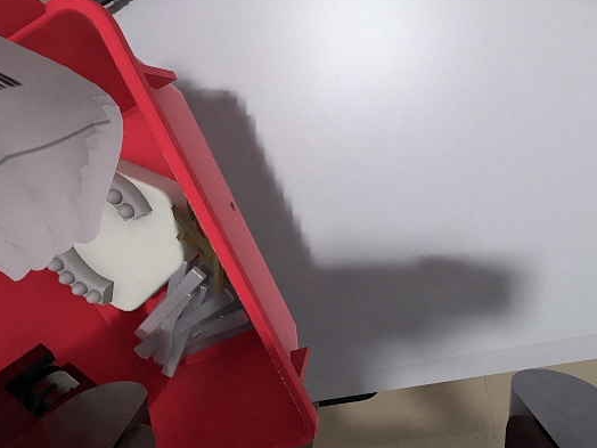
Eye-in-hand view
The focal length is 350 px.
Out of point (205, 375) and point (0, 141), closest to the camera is point (0, 141).
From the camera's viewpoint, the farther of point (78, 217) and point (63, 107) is point (78, 217).
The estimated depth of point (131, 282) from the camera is 0.197 m.
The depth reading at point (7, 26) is 0.117 m.
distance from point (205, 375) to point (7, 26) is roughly 0.184 m
